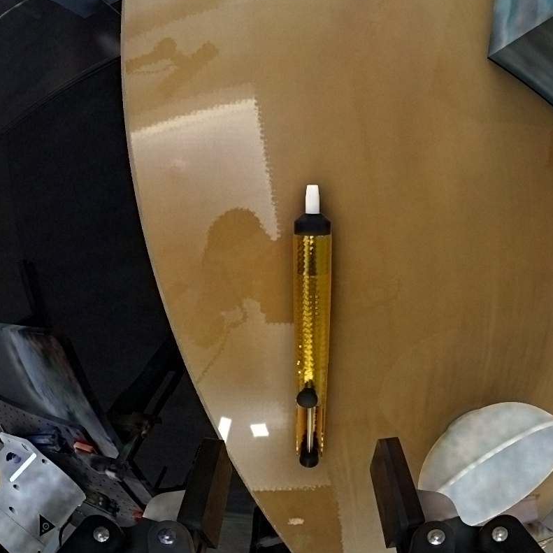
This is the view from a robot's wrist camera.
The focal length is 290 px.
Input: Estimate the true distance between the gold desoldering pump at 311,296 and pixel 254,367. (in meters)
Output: Looks like 0.068 m.
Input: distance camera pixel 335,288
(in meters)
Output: I'd estimate 0.156 m.
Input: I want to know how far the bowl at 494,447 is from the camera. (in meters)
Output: Roughly 0.111 m.
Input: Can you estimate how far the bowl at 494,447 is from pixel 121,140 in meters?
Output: About 1.215 m, straight-line.
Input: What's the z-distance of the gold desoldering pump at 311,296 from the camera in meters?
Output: 0.138 m, roughly.
